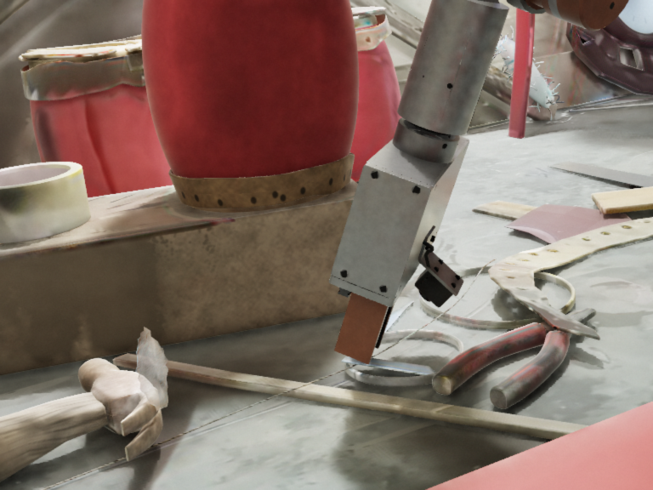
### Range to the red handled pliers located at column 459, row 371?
64.8 cm

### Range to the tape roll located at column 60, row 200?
76.1 cm

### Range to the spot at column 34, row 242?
74.8 cm

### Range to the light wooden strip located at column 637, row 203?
98.9 cm

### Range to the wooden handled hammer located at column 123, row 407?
60.6 cm

